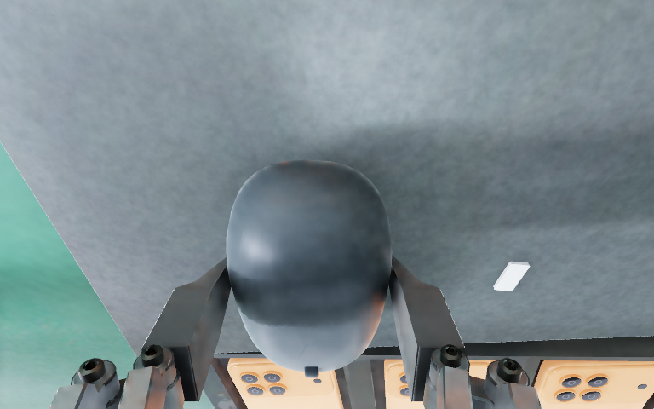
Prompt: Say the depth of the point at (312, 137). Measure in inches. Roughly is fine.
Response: approximately 6 inches

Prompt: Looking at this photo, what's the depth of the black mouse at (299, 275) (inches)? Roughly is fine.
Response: approximately 5 inches

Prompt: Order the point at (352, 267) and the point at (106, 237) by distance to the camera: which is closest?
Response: the point at (352, 267)

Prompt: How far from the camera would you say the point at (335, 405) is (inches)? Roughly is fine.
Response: approximately 12 inches

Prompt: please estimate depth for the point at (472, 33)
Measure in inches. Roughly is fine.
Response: approximately 5 inches

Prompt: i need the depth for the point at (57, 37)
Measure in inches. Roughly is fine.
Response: approximately 5 inches

